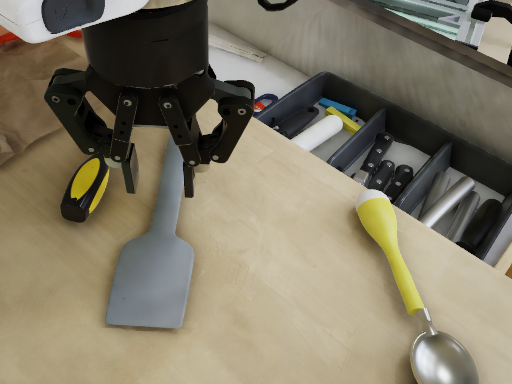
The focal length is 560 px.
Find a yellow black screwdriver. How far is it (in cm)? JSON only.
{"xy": [73, 201], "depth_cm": 43.5}
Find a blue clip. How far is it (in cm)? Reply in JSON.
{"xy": [348, 110], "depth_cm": 83.8}
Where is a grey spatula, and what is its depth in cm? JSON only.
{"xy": [137, 280], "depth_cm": 41.3}
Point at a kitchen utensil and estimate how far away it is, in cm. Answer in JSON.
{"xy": [442, 210], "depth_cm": 68.1}
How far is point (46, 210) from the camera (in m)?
0.459
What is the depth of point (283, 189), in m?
0.492
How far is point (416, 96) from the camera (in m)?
0.800
